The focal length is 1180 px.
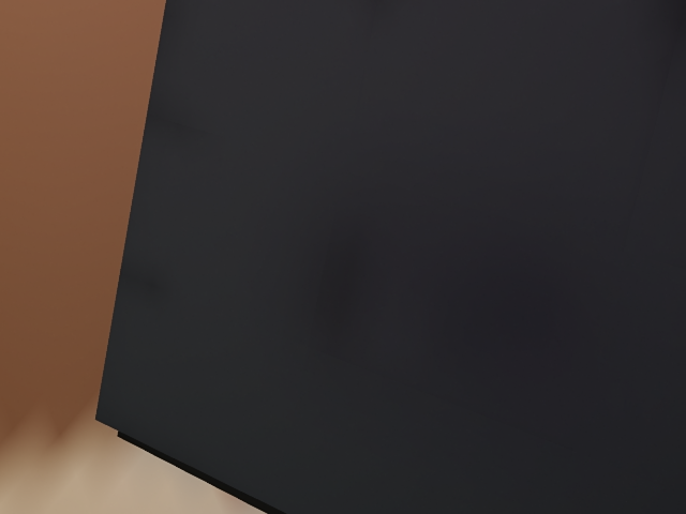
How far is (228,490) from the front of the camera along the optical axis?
473.8 cm

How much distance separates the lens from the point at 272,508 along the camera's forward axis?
15.123 ft

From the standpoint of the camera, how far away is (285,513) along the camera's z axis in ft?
15.004

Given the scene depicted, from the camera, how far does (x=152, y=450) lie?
4976mm

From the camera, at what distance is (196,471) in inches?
190.37

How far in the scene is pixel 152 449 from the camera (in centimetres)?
497.6

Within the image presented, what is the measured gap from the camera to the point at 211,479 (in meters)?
4.789

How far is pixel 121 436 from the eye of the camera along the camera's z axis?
200.03 inches
